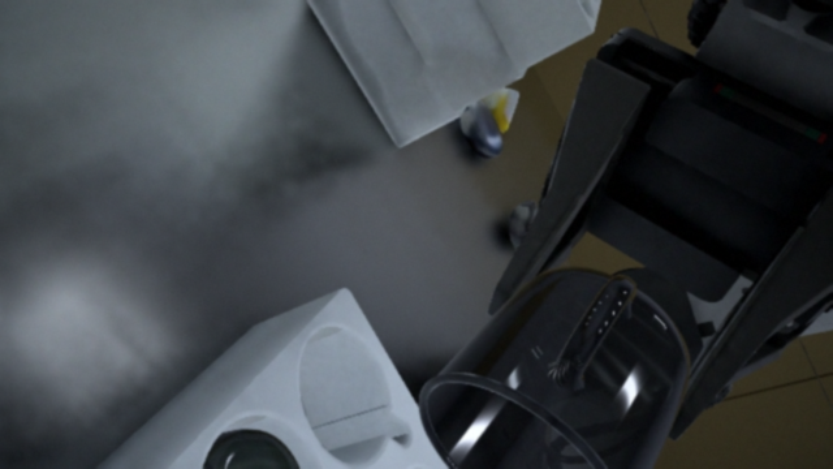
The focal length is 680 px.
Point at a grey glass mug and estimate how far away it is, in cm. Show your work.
Position in the image: (618, 349)
Endpoints: (444, 367), (689, 367)
Span in pixels = 689 - 444 = 245 px
True span ≈ 5.9 cm
Depth = focal length · true span / span in pixels = 680 · 5.9 / 245 = 16.4 cm
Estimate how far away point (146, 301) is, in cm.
29.2
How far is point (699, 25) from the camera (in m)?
0.218
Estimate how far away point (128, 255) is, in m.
0.292
